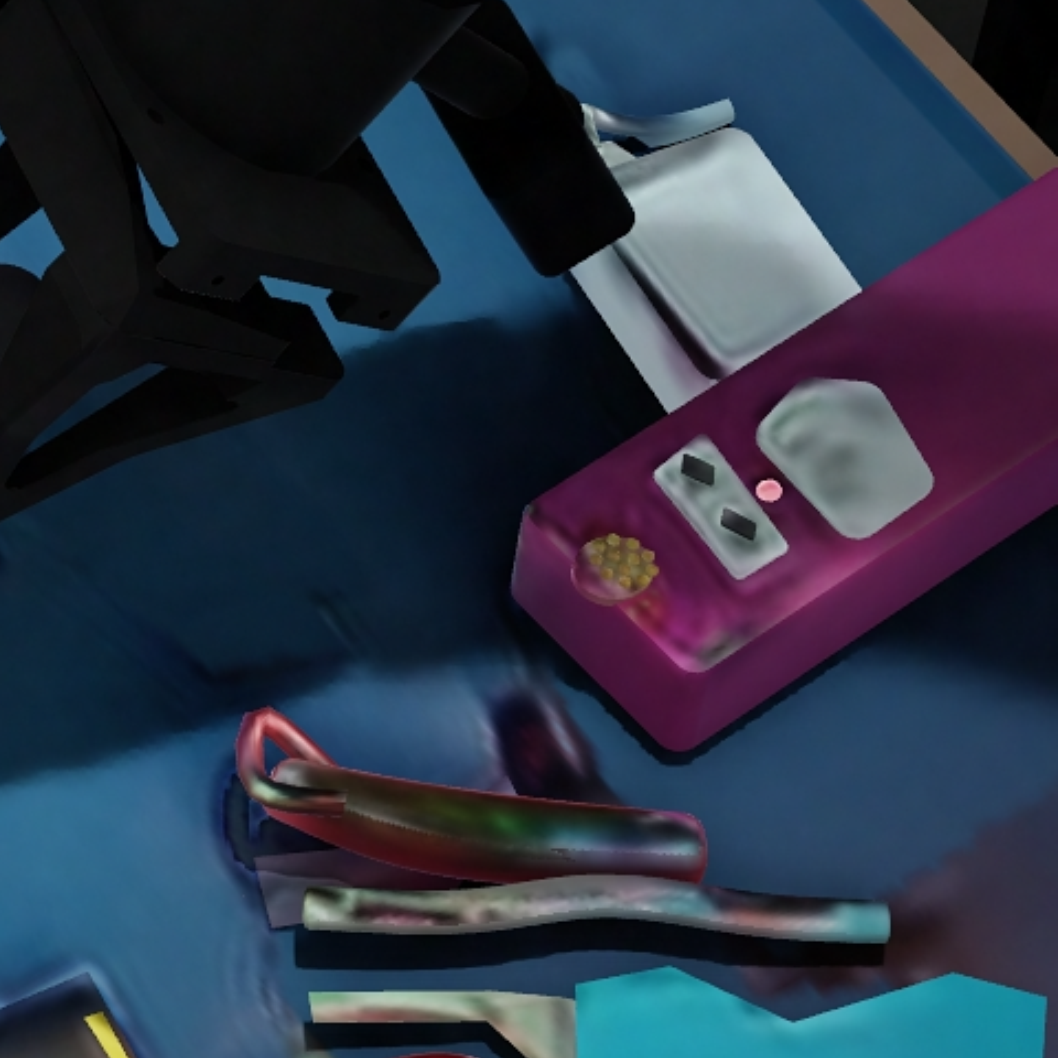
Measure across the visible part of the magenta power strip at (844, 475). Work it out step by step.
Real size ~ 5.9 cm
Edges: (766, 352), (920, 594)
Apparent size = sqrt((920 - 766)**2 + (594 - 352)**2) = 287 px
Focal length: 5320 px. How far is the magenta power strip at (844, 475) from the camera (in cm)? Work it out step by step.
Distance from the camera = focal length * real size / apparent size = 5320 * 5.9 / 287 = 109.4 cm
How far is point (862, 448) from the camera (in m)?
1.090
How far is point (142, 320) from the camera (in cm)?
96.2
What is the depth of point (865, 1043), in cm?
104.5
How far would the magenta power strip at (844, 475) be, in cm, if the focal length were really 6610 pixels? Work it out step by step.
Distance from the camera = focal length * real size / apparent size = 6610 * 5.9 / 287 = 135.9 cm
